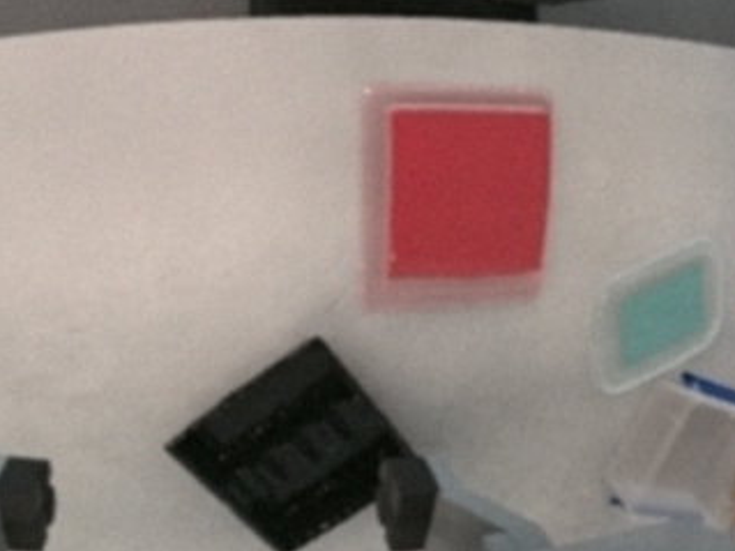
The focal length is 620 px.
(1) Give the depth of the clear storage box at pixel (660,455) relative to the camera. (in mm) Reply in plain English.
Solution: The camera is 528 millimetres from the clear storage box at pixel (660,455).
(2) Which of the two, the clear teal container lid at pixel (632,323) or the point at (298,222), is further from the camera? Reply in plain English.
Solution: Probably the clear teal container lid at pixel (632,323).
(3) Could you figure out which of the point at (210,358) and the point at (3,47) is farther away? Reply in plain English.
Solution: The point at (210,358) is further.
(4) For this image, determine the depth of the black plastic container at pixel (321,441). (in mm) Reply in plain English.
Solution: It's 477 millimetres away.
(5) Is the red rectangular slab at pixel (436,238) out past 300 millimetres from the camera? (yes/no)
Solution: yes
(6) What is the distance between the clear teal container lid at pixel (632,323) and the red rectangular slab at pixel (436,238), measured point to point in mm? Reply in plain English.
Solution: Close to 231 millimetres.
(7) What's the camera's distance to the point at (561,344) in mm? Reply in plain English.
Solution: Its depth is about 537 millimetres.
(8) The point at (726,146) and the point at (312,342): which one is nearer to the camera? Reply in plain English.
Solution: The point at (312,342), by the look of it.
